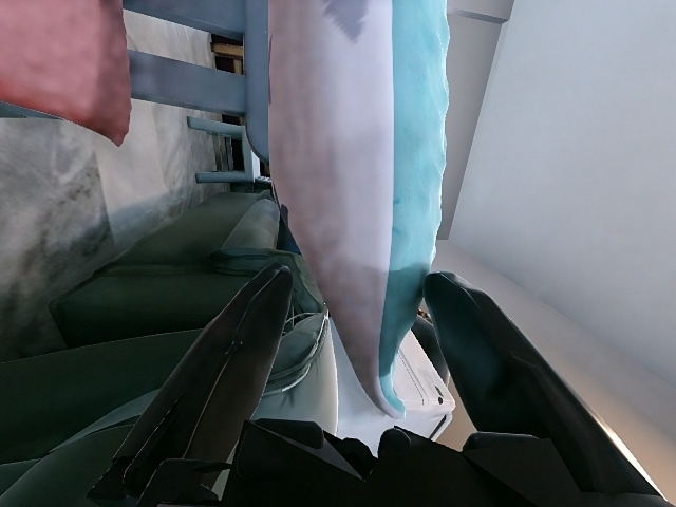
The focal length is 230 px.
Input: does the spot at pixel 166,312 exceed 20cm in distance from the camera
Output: Yes.
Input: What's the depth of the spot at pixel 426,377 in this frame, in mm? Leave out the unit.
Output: 567
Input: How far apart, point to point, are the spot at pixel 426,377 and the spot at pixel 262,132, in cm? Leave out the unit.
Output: 62.1
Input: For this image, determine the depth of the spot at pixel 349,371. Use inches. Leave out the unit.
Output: 23.7
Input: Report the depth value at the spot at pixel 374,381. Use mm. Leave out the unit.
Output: 73
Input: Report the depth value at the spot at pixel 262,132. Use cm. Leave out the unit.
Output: 30.7
